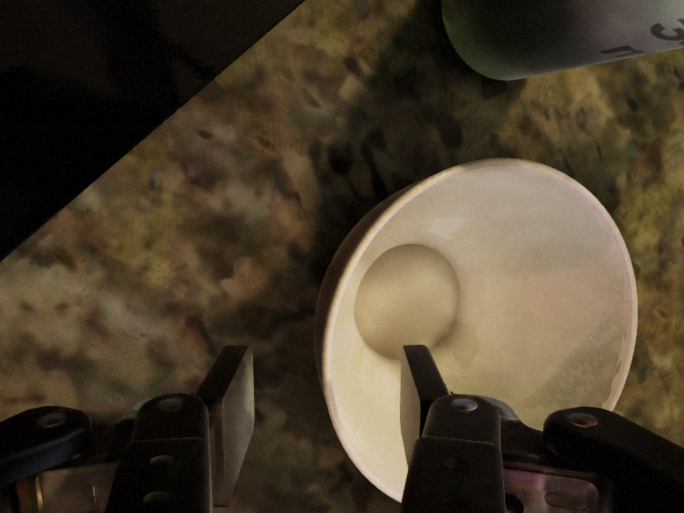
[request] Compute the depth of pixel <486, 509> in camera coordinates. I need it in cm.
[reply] 7.1
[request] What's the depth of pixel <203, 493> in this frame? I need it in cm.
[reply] 7.5
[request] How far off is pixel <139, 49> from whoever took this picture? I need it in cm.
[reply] 20.7
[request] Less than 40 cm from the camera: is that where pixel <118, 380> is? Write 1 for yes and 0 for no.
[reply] 1
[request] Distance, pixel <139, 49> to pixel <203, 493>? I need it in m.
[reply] 0.170
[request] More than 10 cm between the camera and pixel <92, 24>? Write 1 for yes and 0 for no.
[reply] 1
